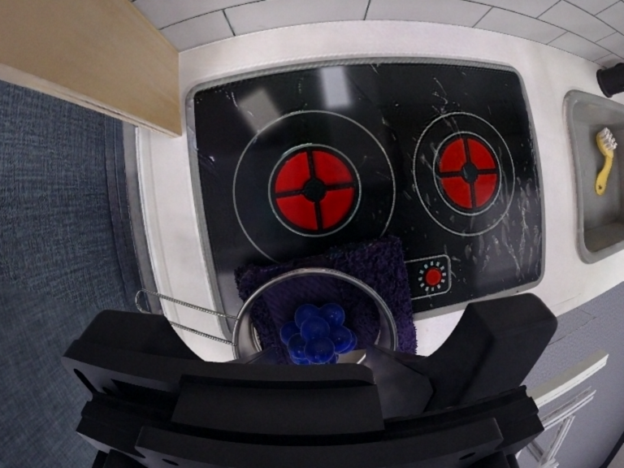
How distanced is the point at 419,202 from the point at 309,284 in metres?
0.09

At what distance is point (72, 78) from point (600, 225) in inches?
21.46

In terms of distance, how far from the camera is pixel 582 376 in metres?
0.21

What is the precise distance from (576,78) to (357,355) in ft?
1.16

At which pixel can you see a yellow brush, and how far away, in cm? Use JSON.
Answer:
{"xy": [608, 145], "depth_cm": 21.7}

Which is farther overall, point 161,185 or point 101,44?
point 161,185

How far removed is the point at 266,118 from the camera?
6.81 inches

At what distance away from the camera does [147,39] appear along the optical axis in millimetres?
122

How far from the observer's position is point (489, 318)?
0.140 ft

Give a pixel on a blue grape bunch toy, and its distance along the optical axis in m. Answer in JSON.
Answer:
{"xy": [327, 341], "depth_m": 0.149}

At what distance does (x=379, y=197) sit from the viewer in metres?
0.18

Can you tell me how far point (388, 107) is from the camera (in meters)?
0.17

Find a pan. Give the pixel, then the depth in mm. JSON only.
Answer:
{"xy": [240, 338], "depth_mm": 155}

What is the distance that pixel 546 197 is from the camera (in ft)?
0.60

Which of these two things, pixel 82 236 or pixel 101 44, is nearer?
pixel 101 44

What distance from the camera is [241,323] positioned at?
0.15 m

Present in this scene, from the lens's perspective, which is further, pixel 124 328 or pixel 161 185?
pixel 161 185

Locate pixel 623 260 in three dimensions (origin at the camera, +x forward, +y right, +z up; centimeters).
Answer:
(19.0, 39.4, -3.3)

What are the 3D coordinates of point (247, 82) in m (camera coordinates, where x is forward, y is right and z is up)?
(0.169, -0.045, 0.105)

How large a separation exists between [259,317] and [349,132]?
135mm
